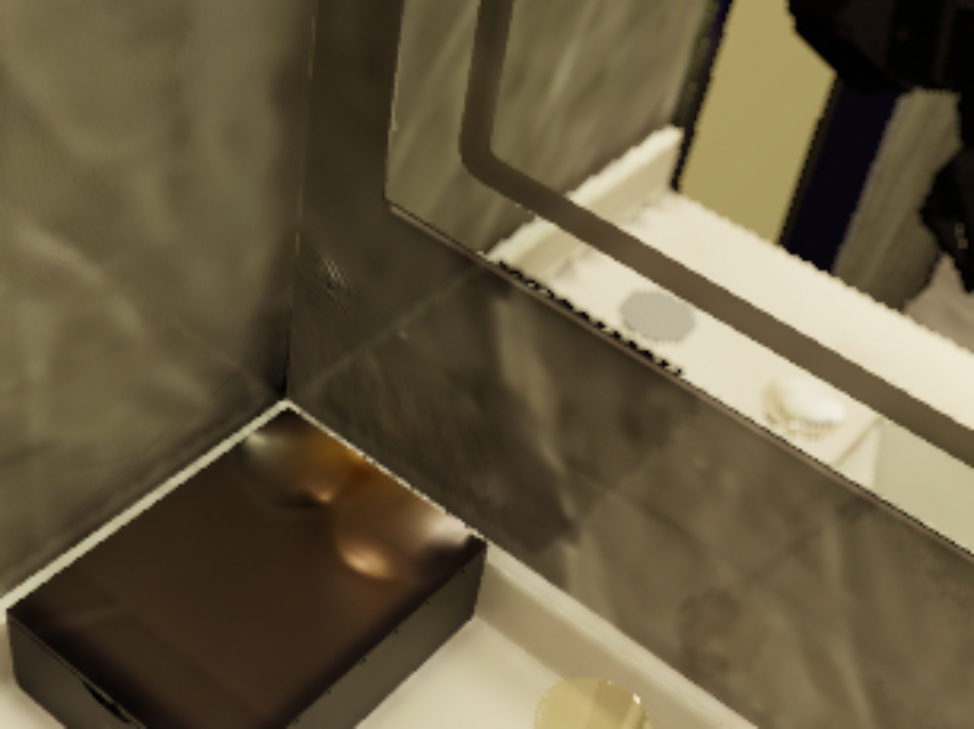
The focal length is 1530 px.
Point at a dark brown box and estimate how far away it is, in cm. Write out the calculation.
Position in the image: (351, 577)
Opposite edges: (150, 506), (355, 725)
Span in pixels = √((355 - 150)² + (725 - 506)²) = 300 px
Actual span ≈ 19.5 cm
Depth = focal length × actual span / span in pixels = 1530 × 19.5 / 300 = 99.5 cm
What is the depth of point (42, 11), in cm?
71.5
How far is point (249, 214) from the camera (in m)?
0.94
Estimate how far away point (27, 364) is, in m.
0.85
